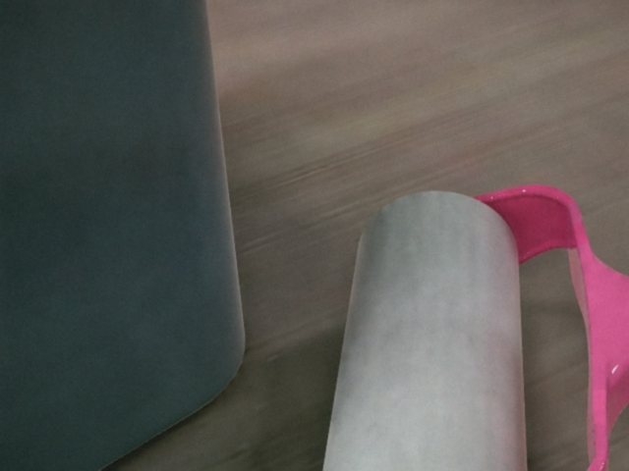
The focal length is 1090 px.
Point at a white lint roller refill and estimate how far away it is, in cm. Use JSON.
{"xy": [451, 272], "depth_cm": 25.4}
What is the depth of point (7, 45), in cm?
20.4
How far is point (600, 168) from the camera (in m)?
0.360
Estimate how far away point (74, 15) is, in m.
0.210
